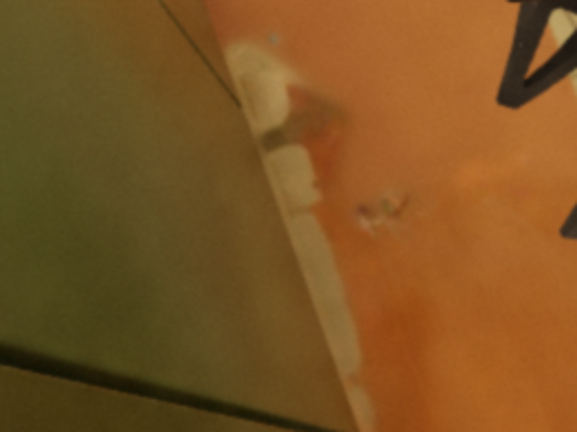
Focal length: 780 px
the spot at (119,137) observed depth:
544 millimetres
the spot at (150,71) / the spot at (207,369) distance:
298 millimetres
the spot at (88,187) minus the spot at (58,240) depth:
64 millimetres
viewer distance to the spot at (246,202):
869 millimetres
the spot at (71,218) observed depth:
416 millimetres
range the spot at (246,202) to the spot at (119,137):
335 millimetres
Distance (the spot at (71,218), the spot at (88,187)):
43 millimetres
